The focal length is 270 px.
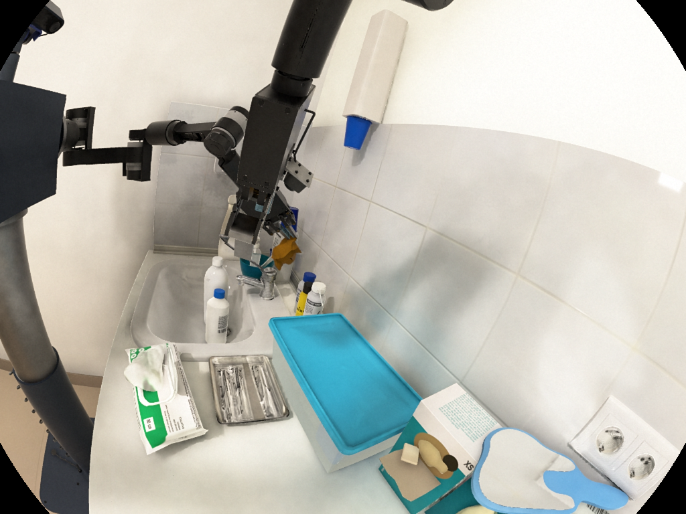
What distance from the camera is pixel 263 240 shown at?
1.156 m

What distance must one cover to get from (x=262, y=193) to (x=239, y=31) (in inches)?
39.48

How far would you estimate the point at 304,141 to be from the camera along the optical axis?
1.055 meters

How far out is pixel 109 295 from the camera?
2.936 feet

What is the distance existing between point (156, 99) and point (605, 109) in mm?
1237

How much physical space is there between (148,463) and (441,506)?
1.552 ft

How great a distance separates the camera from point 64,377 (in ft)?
1.195

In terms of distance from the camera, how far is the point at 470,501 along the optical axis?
0.225m

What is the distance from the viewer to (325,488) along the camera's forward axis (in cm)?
33.4

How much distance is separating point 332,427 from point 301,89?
1.371ft

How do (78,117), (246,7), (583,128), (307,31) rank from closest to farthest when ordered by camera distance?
(307,31), (583,128), (78,117), (246,7)

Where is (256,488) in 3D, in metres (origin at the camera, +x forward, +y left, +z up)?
(0.302, 0.138, -0.371)

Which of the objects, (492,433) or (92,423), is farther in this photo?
(92,423)

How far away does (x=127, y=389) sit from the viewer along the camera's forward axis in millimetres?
370

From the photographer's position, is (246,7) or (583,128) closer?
(583,128)

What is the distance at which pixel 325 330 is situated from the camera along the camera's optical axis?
580 mm

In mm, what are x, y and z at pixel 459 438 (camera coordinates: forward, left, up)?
(252, -140, -218)

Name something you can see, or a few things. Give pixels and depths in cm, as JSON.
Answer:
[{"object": "medium white bottle", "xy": [213, 312], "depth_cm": 71.3}, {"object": "metal instrument tray", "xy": [256, 408], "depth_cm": 46.1}, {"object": "chrome tap", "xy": [266, 287], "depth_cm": 81.8}, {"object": "blue box lid", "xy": [353, 371], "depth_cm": 47.4}, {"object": "blue-rimmed hand mirror", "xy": [503, 478], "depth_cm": 18.2}, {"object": "orange-brown cloth", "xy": [283, 249], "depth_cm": 74.1}]
